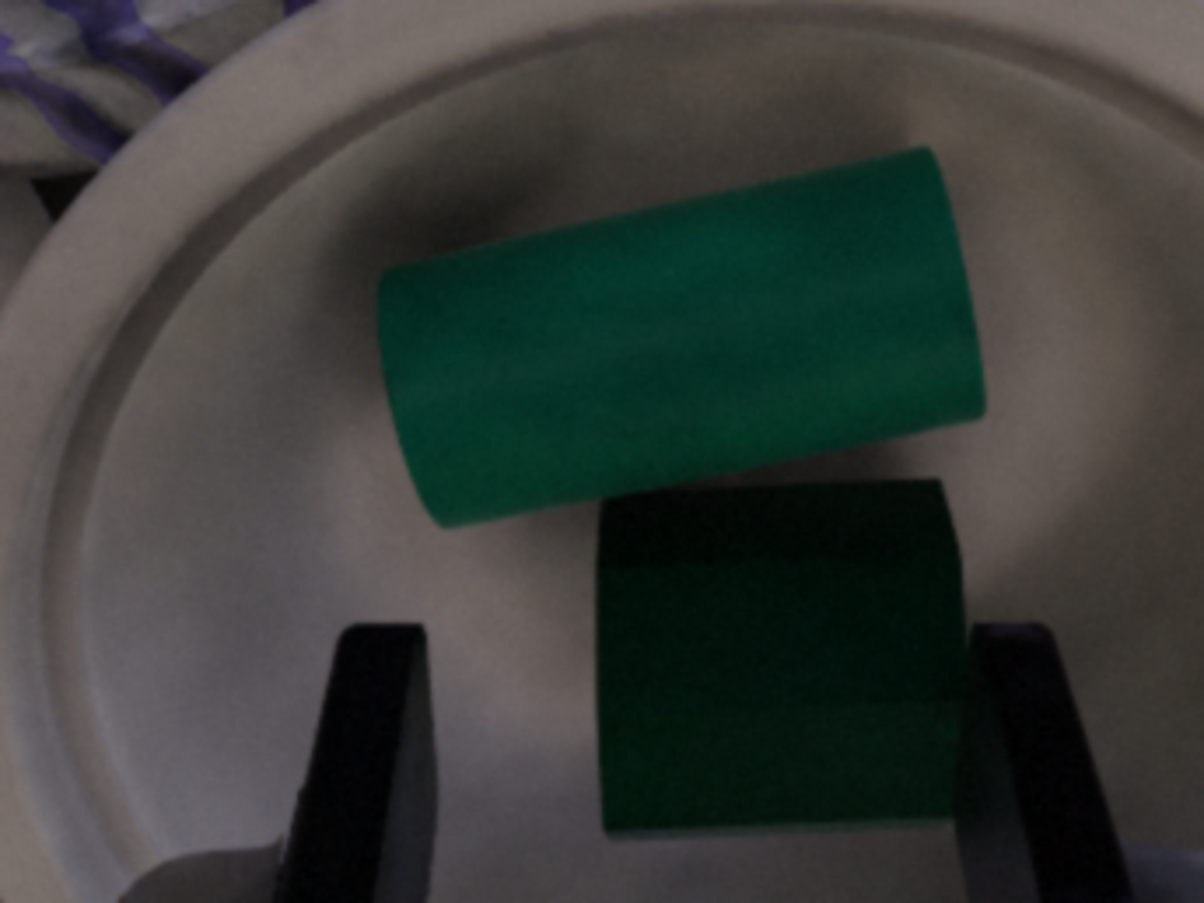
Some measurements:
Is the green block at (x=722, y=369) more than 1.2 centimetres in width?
yes
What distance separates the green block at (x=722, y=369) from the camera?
19.2 centimetres
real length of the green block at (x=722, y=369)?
5.8 centimetres
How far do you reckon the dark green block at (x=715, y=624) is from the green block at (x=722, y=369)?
2.9 centimetres
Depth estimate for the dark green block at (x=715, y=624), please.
20.3 centimetres
